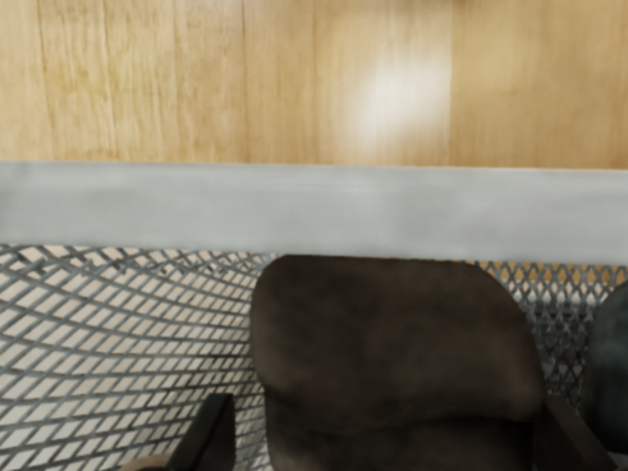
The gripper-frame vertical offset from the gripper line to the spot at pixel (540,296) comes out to 0.9 in up.
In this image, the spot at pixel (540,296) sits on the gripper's right.
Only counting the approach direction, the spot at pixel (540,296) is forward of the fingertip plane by 1.5 in.
